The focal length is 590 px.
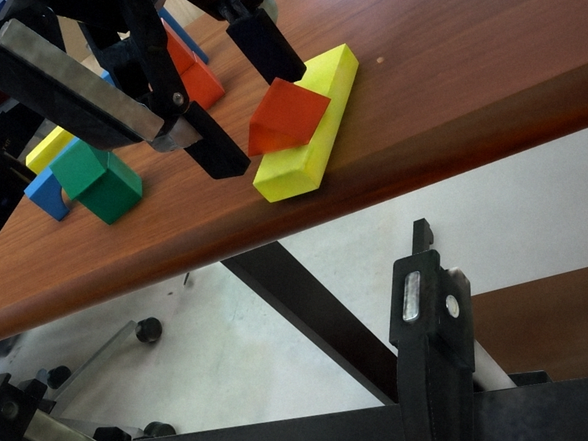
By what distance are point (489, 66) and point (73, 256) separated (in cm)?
28.3

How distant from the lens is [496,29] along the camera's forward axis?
0.25m

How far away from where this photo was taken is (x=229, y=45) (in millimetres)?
472

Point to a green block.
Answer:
[80, 176]

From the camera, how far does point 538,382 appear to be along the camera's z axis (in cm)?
24.1

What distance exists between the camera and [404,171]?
0.807 ft

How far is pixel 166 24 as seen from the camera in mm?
391

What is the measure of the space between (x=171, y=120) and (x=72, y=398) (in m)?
1.49

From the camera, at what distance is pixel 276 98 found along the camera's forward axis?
0.880ft

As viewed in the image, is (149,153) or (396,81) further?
(149,153)

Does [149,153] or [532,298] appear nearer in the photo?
[149,153]

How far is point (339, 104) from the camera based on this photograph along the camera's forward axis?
0.29 m

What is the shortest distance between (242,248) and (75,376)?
1405mm

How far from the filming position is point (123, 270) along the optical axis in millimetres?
340

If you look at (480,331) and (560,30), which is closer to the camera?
(560,30)

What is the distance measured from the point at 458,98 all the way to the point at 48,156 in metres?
0.39

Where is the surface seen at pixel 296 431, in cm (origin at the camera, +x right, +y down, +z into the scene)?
(0.1, 8.5, 24.0)

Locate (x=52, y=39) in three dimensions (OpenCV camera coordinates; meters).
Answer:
(-0.077, -0.058, 0.188)

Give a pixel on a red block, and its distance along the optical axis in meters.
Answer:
(277,124), 0.261 meters
